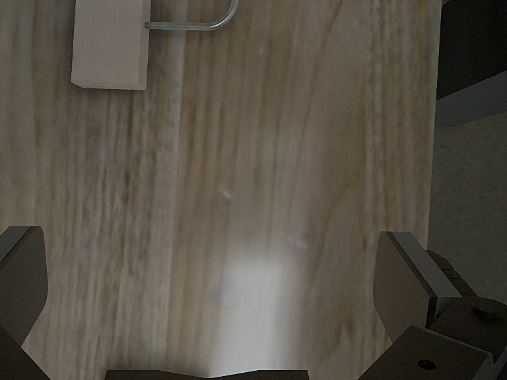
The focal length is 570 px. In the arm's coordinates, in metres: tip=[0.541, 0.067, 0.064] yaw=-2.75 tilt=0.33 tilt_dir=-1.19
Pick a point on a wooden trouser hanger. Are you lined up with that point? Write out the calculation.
Wooden trouser hanger: pixel (102, 63)
Going straight down, the gripper lands at: (216, 231)
Offset right in the image: about -0.046 m
Offset up in the image: about 0.065 m
Image right, in the arm's axes = (cos(yaw), sin(yaw)) = (cos(-2.75), sin(-2.75)) = (-0.924, -0.382)
Image up, in the arm's axes = (-sin(yaw), cos(yaw)) = (0.382, -0.924)
Move = offset right * image right + offset up * image up = -0.046 * (-0.924, -0.382) + 0.065 * (0.382, -0.924) = (0.067, -0.042) m
New position = tip + move = (0.541, 0.067) + (0.067, -0.042) = (0.608, 0.025) m
Length of the move = sqrt(0.067^2 + (-0.042)^2) = 0.079 m
Lined up (within 0.02 m)? 0.079 >= 0.02, so no
